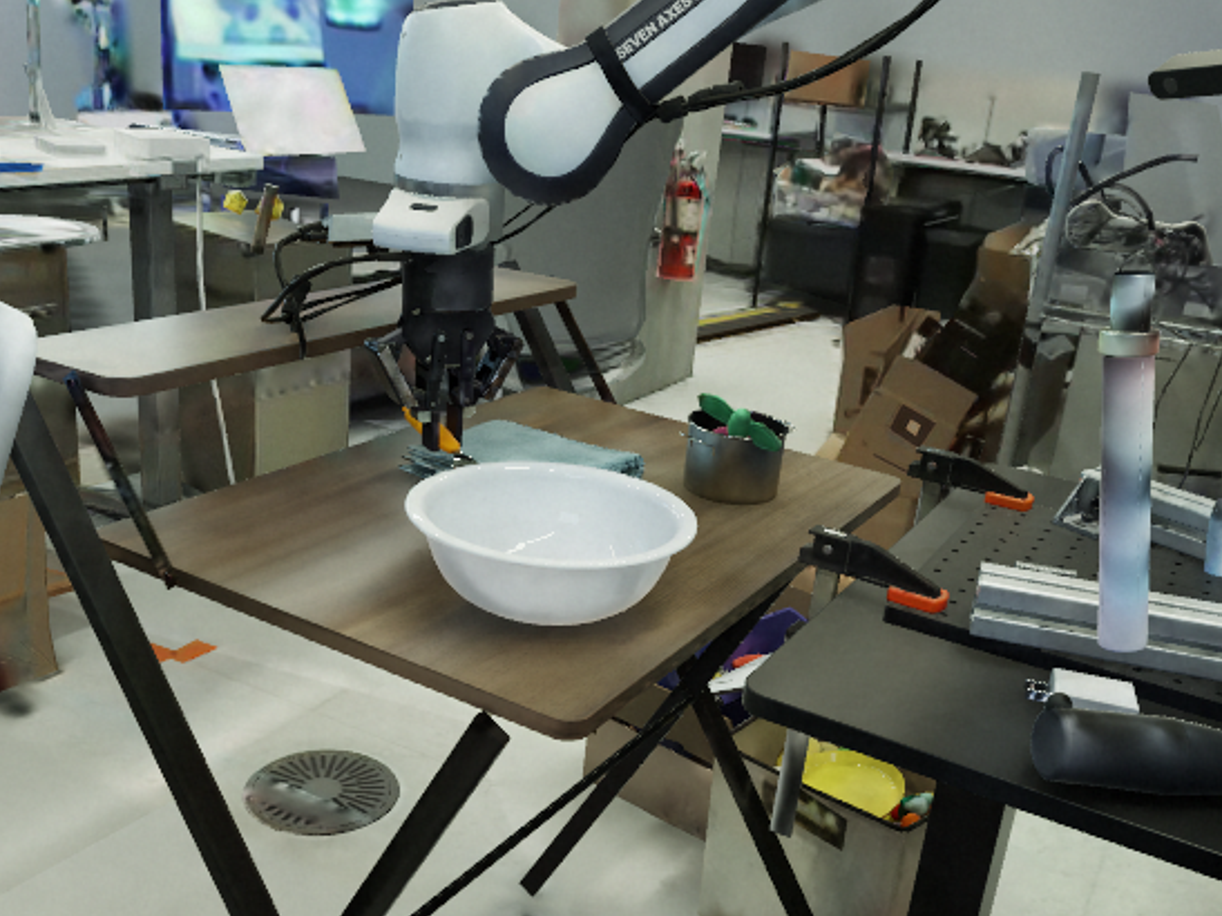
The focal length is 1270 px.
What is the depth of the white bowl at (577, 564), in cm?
85.7
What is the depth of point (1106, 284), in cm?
196.5
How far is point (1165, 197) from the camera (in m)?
2.117
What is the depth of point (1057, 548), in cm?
101.8
